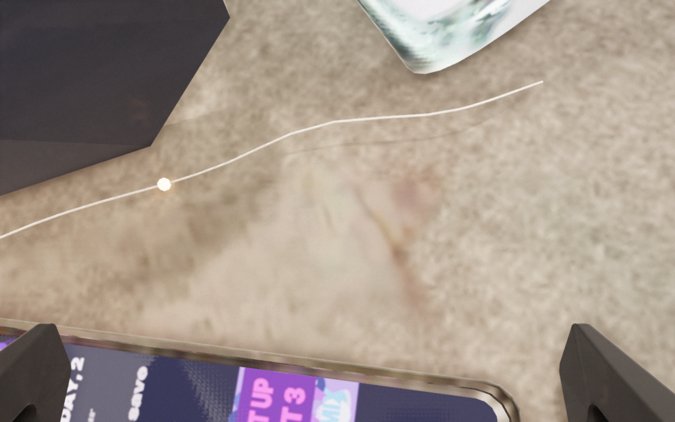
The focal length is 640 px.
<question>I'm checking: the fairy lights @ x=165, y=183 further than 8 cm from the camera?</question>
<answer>Yes.</answer>
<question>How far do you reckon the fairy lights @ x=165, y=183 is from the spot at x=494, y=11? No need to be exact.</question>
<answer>9 cm.</answer>
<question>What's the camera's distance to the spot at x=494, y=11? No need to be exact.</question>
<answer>16 cm.</answer>
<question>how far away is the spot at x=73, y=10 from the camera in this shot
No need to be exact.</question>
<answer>13 cm.</answer>
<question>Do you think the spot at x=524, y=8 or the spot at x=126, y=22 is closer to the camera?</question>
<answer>The spot at x=126, y=22.</answer>
